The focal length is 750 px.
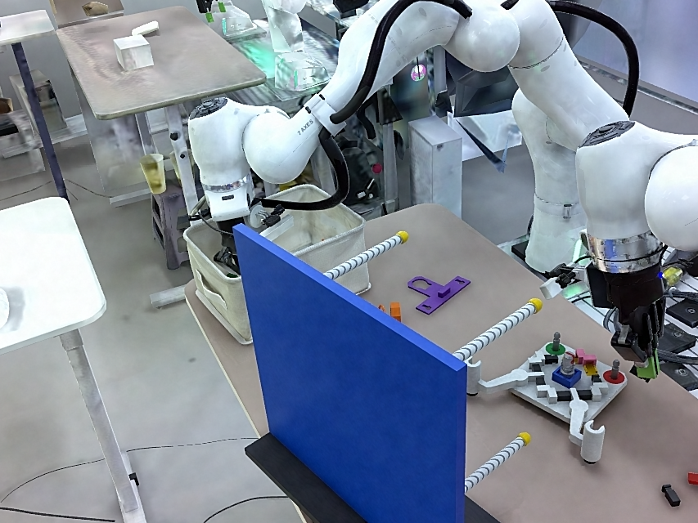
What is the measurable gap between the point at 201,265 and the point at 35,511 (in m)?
1.270

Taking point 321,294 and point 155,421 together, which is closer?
point 321,294

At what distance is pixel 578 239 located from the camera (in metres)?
1.582

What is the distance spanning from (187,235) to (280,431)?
0.469m

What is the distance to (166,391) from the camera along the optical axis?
100.03 inches

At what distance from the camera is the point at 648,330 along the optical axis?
1006 mm

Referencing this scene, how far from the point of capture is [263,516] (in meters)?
2.085

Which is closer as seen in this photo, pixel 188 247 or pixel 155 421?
pixel 188 247

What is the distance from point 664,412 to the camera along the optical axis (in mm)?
1119

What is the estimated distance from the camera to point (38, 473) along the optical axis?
2270 millimetres

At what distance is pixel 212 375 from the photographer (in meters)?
2.591

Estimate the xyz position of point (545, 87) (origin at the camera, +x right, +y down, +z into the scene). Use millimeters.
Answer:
(354, -316, 1373)

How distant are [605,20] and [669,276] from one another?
549 mm

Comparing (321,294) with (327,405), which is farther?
(327,405)

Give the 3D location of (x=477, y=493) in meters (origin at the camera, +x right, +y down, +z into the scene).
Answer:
(0.172, 0.312, 1.019)

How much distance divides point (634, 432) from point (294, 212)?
75.2cm

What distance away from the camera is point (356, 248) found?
1.356 meters
